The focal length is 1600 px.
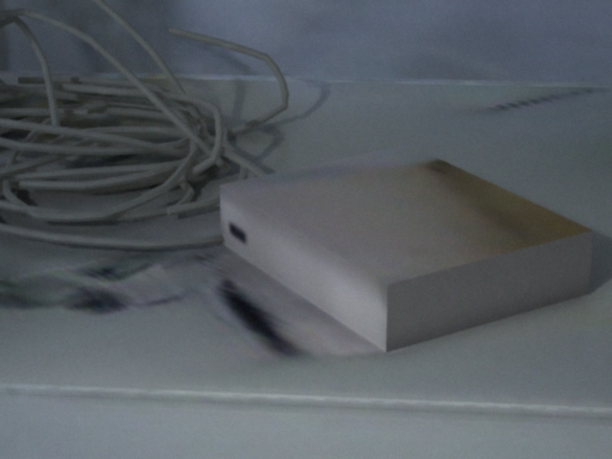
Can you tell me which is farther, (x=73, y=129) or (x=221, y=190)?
(x=73, y=129)

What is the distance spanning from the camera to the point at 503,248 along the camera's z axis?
23.37 inches

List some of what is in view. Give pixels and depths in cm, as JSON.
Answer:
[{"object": "flat white box", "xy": [354, 222], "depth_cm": 61.8}]

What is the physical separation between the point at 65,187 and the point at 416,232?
0.597 feet

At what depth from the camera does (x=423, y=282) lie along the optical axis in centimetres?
57.2

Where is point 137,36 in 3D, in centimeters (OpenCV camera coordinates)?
(-8.4, -9.5, 79.1)

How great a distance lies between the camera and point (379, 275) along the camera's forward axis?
57.0cm

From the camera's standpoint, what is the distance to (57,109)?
79.0 cm

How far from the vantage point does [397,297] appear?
0.567 metres

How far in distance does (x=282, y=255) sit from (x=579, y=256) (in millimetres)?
114

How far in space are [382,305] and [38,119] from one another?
0.296m

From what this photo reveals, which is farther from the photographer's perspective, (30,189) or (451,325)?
(30,189)

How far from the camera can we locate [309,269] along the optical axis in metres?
0.608

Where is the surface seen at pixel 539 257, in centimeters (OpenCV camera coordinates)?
(8.7, 1.1, 59.9)

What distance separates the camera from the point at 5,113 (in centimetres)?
78.8

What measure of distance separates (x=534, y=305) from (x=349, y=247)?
0.074m

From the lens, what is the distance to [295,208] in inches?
24.89

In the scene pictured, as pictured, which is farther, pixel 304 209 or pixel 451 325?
pixel 304 209
